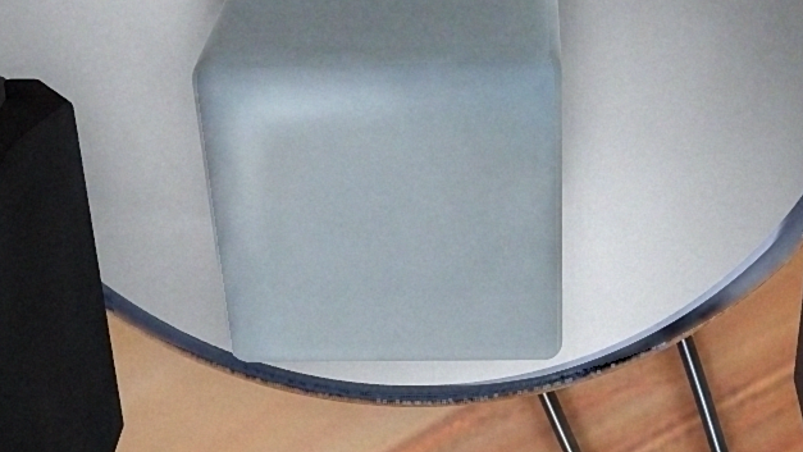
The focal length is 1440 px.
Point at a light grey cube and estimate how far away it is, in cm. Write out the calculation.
Position in the image: (357, 82)
Opposite edges: (202, 154), (562, 152)
Apparent span = sqrt((562 - 202)**2 + (154 - 152)**2) = 360 px
True span ~ 2.4 cm
Distance = focal length * true span / apparent span = 1440 * 2.4 / 360 = 9.6 cm
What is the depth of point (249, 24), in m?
0.100
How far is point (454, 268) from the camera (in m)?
0.102
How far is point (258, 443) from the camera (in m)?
0.177
